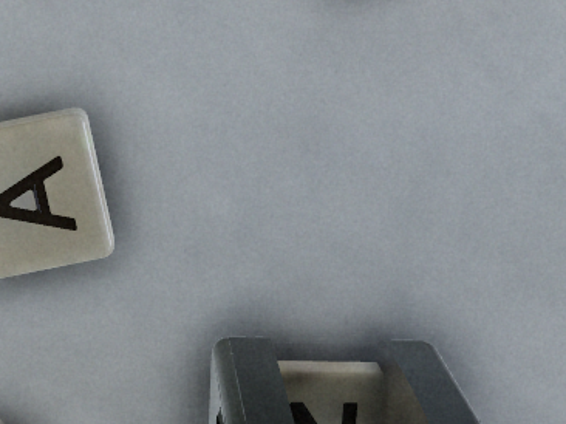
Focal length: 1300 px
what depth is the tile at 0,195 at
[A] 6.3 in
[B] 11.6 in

A

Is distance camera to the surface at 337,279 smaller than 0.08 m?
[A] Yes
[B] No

B

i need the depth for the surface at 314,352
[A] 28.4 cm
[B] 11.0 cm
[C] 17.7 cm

C

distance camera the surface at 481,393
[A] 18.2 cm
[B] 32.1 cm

A

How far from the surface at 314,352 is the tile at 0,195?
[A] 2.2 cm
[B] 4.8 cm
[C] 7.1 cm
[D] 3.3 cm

B

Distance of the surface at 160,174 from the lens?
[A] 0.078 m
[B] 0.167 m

B

